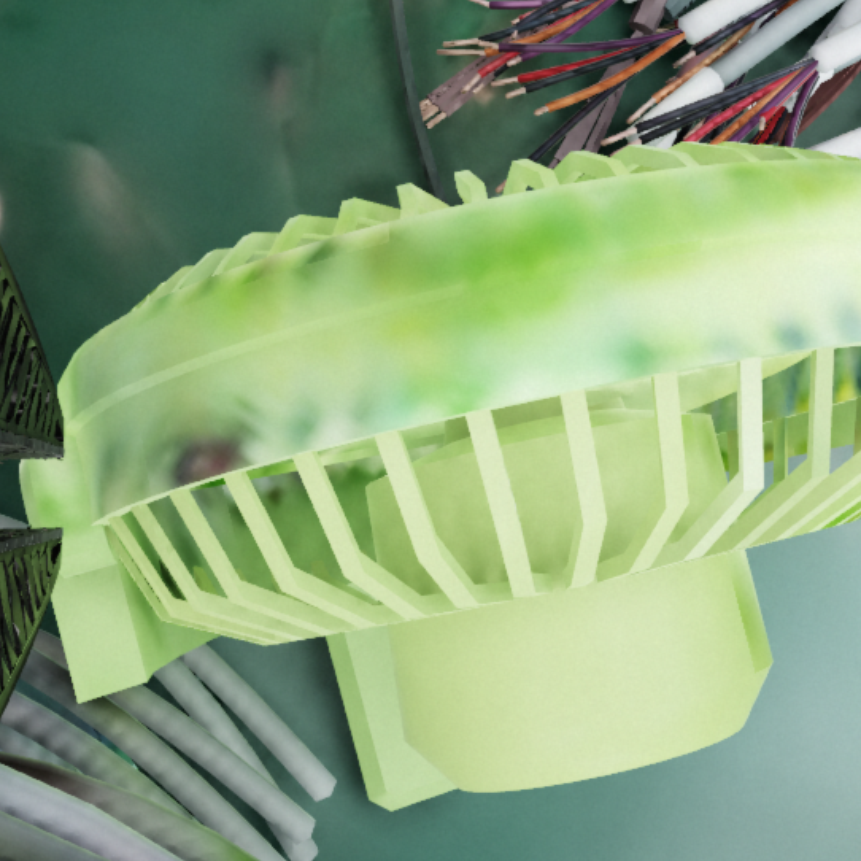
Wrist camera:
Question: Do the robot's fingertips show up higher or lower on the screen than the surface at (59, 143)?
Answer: In the image, the robot's fingertips appear lower than the surface at (59, 143).

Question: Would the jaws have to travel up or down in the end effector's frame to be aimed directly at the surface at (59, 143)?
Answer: In the gripper's own frame, the vertical direction toward the surface at (59, 143) is up.

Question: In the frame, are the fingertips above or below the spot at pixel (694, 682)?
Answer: In the frame, the fingertips are above the spot at pixel (694, 682).

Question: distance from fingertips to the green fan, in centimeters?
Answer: The green fan is located 6.8 cm from the end effector's fingertips.

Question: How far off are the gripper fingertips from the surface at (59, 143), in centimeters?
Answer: Distance from the claw tips to the surface at (59, 143) is estimated at 15.2 cm.

